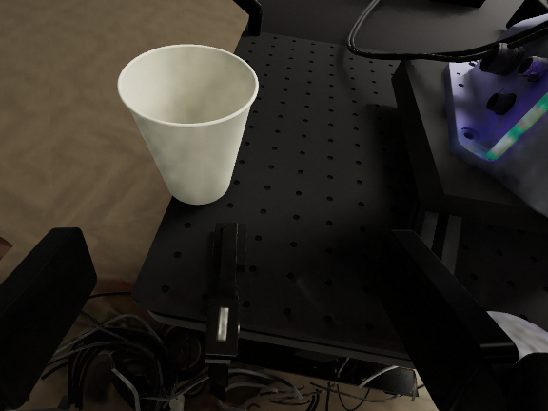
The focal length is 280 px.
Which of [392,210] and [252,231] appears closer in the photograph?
[252,231]

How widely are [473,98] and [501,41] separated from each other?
0.050 metres

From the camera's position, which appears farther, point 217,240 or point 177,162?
point 217,240

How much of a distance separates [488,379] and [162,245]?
8.29 inches

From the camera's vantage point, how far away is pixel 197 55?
0.693 ft

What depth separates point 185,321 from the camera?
20.8 cm

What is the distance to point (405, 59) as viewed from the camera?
34.6 cm

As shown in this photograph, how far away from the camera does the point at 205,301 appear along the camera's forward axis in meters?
0.203

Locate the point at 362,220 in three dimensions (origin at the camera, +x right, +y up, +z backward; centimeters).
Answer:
(8.0, -1.4, -27.2)

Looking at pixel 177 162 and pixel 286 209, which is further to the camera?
pixel 286 209

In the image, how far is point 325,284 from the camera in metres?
0.228

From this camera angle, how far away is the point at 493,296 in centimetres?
25.0

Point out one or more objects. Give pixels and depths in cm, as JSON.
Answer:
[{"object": "white paper cup", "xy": [172, 98], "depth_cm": 22.8}]

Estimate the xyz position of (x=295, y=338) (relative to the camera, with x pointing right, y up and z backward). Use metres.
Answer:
(0.014, -0.099, -0.214)

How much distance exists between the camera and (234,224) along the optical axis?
221 mm

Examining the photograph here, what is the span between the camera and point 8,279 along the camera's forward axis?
5.6cm

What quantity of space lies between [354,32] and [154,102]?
1.226 feet

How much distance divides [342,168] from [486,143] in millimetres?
117
